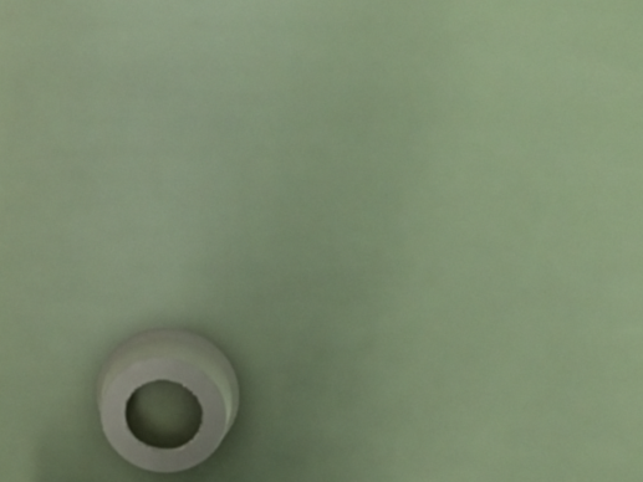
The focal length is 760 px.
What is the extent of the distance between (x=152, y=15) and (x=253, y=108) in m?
0.034

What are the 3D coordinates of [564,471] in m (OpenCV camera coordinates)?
(0.070, 0.066, 0.205)

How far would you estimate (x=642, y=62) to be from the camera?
193mm

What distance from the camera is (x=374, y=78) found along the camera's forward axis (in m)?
0.184

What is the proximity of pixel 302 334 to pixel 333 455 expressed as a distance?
34 millimetres

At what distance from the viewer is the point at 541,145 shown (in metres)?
0.192

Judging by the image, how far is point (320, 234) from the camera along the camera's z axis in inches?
7.34

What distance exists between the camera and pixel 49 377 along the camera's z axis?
0.182 metres

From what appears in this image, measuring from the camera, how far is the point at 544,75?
0.622 ft

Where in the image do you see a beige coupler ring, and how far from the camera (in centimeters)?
(172, 358), 17.0 centimeters

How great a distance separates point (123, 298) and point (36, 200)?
1.27 inches

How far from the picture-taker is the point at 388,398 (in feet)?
0.637

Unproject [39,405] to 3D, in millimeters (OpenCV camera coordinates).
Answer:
(-71, 44, 183)

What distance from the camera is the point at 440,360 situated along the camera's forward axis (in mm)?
195
